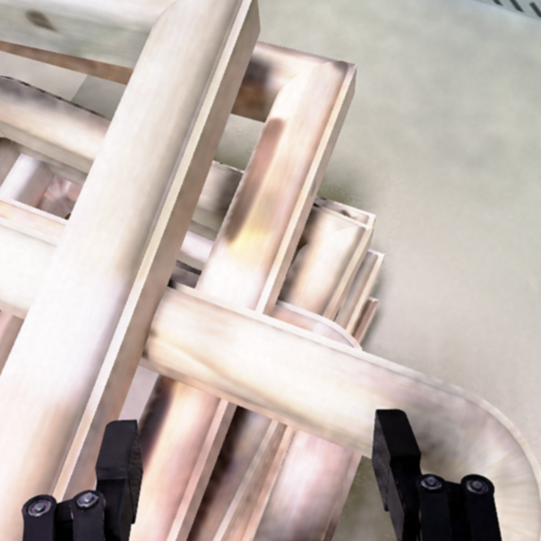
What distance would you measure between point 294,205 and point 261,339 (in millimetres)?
98

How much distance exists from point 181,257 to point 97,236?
1.058 feet

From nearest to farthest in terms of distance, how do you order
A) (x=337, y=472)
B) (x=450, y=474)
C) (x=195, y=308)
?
(x=450, y=474), (x=195, y=308), (x=337, y=472)

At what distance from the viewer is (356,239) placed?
15.57 inches

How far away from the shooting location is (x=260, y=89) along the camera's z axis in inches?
13.79

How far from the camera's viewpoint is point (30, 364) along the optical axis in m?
0.210

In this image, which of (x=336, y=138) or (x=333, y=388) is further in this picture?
(x=336, y=138)

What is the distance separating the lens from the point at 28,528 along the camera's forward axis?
13.8 cm

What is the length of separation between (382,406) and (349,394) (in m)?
0.012

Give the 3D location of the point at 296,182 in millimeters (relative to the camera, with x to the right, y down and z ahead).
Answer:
(13, -44, 324)

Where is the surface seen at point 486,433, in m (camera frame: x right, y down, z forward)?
(0.076, 0.058, 0.230)

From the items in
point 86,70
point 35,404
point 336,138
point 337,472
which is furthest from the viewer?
point 86,70

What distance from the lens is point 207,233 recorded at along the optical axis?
511mm

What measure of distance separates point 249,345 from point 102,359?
0.180ft

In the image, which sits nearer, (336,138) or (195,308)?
(195,308)

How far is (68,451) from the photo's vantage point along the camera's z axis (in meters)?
0.212

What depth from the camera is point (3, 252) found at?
10.49 inches

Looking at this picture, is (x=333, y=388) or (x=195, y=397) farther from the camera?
(x=195, y=397)

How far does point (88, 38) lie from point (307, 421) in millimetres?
189

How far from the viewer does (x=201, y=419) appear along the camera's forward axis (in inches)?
11.14

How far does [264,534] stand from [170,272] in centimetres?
13.3

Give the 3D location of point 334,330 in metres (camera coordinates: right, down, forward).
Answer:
(0.033, 0.031, 0.337)

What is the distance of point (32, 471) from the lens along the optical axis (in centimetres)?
20.1
